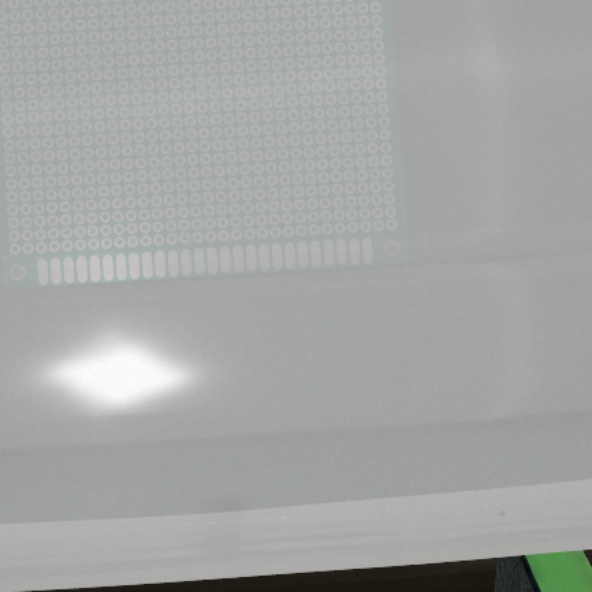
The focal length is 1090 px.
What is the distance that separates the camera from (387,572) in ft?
0.719

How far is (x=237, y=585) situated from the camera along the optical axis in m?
0.216

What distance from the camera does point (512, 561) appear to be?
0.145m

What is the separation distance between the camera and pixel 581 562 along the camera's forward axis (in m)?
0.140

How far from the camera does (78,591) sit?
0.700ft

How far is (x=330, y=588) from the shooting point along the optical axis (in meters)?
0.217

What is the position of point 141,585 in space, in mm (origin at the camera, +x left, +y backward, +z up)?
(30, -215, -56)

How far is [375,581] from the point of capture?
0.218 metres

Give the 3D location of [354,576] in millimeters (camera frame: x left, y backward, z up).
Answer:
(-11, -218, -55)

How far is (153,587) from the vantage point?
215mm

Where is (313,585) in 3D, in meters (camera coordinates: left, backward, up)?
(-0.003, -0.217, -0.056)

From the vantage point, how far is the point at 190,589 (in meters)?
0.215
